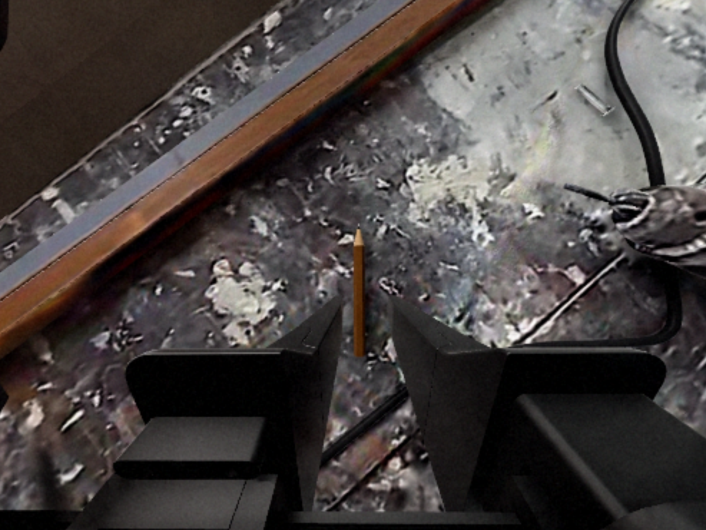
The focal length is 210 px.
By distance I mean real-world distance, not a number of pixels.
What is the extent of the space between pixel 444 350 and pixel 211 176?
150 millimetres

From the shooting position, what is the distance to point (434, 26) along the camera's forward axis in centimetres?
14.0

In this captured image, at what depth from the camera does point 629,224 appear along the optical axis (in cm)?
11.8

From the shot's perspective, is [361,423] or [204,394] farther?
[361,423]

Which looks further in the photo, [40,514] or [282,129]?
[282,129]

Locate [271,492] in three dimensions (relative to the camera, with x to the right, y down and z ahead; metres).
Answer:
(-0.014, 0.037, 0.035)

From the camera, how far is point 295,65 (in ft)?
0.42

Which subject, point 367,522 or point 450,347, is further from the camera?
point 450,347

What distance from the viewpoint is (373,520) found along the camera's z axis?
36 millimetres

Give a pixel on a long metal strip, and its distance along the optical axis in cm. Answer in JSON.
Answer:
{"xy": [332, 80], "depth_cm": 13.0}

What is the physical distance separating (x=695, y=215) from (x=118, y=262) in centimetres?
31.1

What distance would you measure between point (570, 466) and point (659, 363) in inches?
1.01

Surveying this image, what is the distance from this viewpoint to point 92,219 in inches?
4.82

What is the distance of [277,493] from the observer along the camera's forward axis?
0.04m

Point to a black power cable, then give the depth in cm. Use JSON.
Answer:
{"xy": [633, 115], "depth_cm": 14.0}

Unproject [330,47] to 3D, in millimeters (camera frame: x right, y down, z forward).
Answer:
(-16, -135, 130)

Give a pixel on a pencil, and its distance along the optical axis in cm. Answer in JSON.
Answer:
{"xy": [358, 344], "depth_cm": 13.4}

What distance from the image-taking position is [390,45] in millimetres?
131

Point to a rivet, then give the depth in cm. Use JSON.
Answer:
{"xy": [589, 95], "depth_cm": 14.8}

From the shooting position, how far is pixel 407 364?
0.272ft
